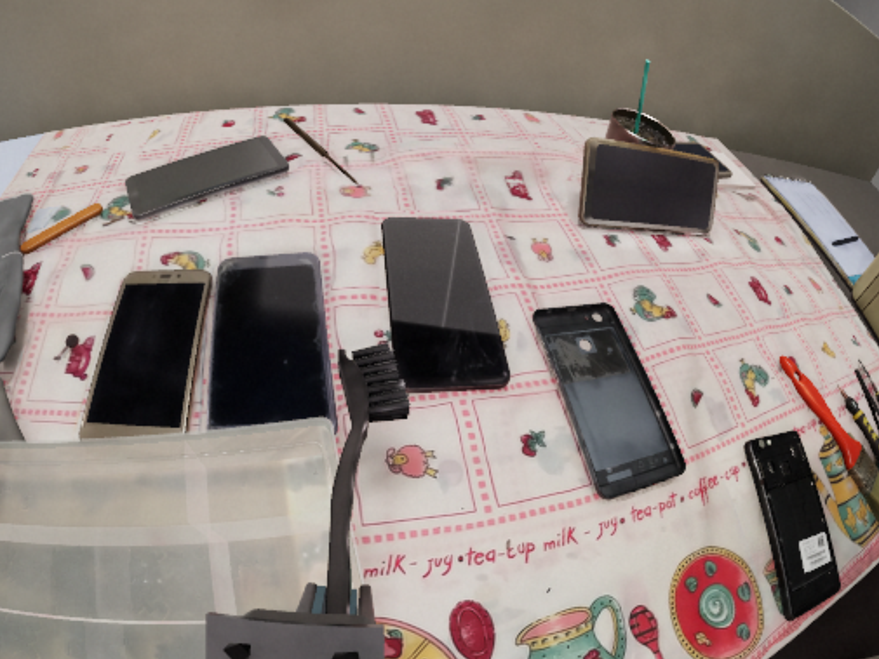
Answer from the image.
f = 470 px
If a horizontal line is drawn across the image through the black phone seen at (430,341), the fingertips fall below it.
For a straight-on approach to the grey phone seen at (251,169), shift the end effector 10.4 centimetres to the left and 24.9 centimetres up.
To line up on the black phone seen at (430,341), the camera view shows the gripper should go up.
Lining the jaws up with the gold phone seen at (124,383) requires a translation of 14.9 centimetres to the left and 6.1 centimetres up.
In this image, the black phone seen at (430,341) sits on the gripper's right.
